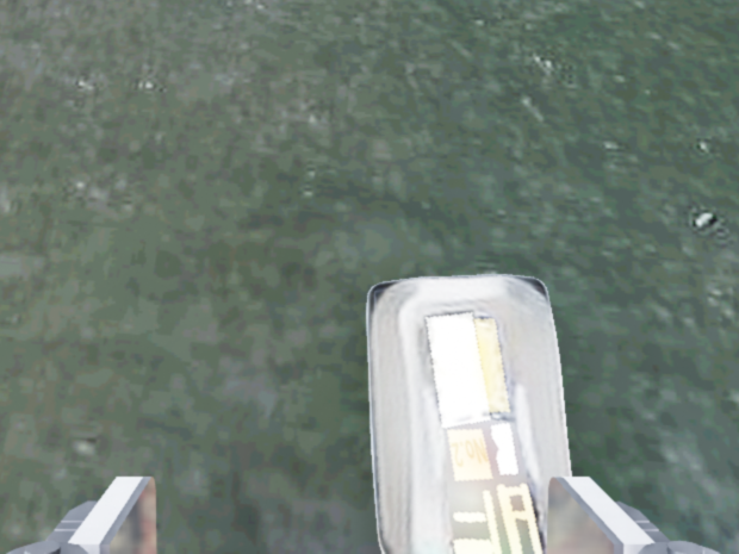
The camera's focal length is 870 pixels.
Along the camera's viewing axis, the spot at pixel column 35, row 224 is 278 millimeters out.
Aiming the end effector at the spot at pixel column 35, row 224 requires, in the camera image, a move up.
The lateral offset of the spot at pixel column 35, row 224 from the gripper fingertips is 96 millimeters to the left.
